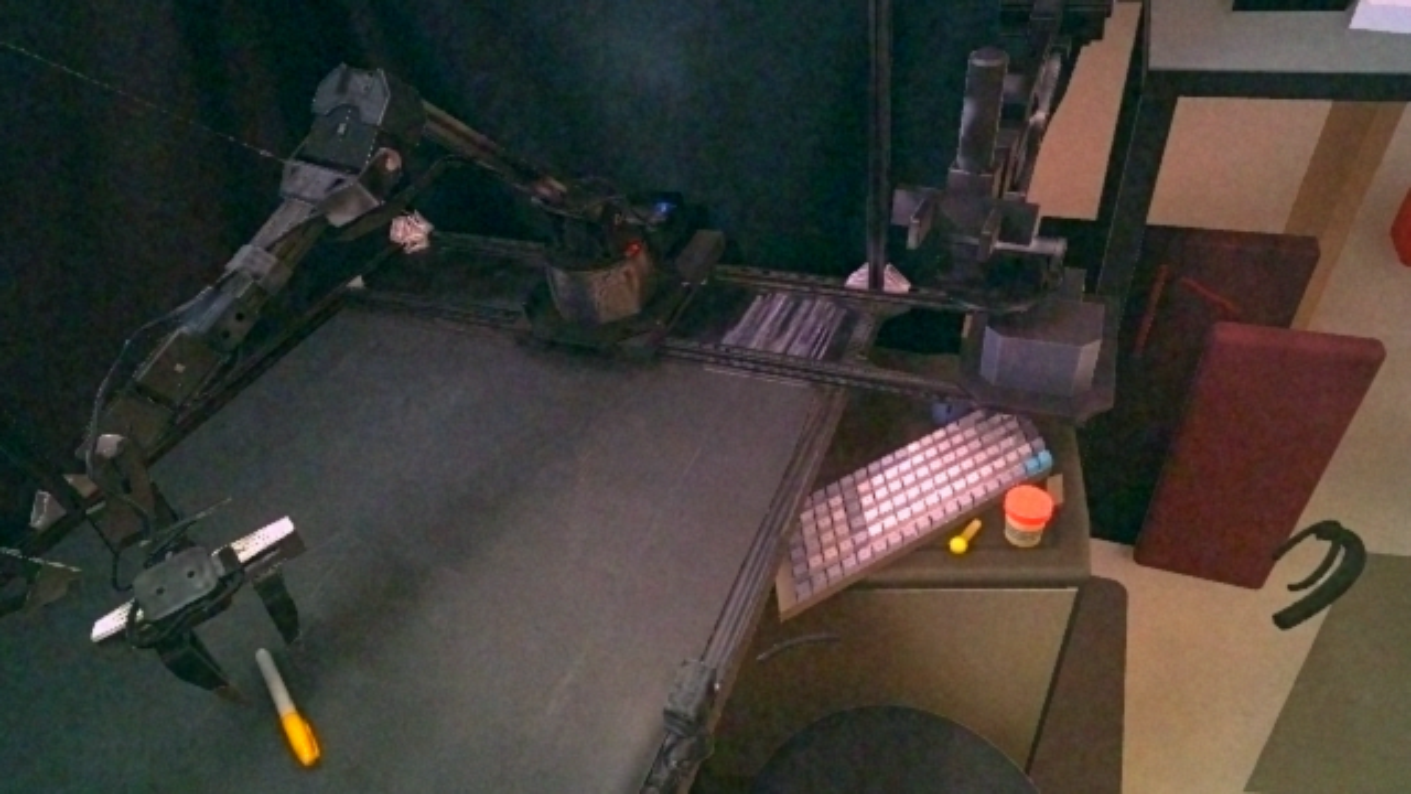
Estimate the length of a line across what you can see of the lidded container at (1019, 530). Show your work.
Physical size ≈ 6.4 cm
Edge pixels: (1029, 485), (1029, 546)
Size in pixels = 546 − 485 = 61 px
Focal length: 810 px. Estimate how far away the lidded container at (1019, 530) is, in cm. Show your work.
Distance from the camera = focal length × physical size ÷ size in pixels = 810 × 6.4 ÷ 61 = 85.0 cm
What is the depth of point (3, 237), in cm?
80.6
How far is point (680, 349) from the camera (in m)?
0.980
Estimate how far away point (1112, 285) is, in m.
1.188
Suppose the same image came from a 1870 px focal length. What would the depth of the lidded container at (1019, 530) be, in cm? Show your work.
Distance from the camera = focal length × physical size ÷ size in pixels = 1870 × 6.4 ÷ 61 = 196.2 cm
